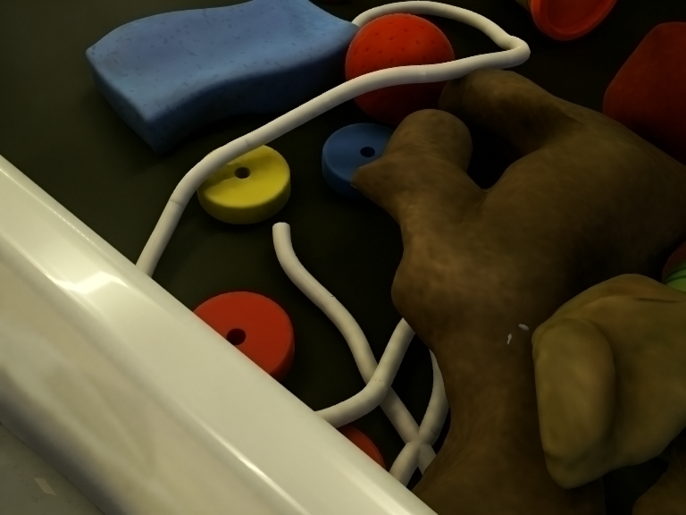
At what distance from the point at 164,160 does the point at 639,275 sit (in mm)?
191

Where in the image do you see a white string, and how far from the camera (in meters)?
(204, 168), 0.253 meters

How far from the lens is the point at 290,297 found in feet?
0.792

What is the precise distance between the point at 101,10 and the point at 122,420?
28.8cm

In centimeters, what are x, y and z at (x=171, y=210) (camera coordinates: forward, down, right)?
(24.8, -1.7, -6.3)

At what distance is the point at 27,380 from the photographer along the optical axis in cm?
17.9

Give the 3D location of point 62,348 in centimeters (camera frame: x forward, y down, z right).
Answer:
(12.6, 1.7, -5.2)

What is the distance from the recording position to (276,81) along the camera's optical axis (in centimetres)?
29.0

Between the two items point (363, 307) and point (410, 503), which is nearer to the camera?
point (410, 503)

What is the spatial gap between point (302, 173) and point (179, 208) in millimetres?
56

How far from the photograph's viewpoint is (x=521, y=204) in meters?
0.198

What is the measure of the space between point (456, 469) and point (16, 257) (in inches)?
4.15

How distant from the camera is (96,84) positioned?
11.91 inches

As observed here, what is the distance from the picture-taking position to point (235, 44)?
30.2cm

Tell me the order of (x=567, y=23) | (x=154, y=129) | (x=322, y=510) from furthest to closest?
(x=567, y=23) → (x=154, y=129) → (x=322, y=510)

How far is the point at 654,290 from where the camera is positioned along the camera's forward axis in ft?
0.559

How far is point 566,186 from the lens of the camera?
0.650 ft

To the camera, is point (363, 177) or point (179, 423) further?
point (363, 177)
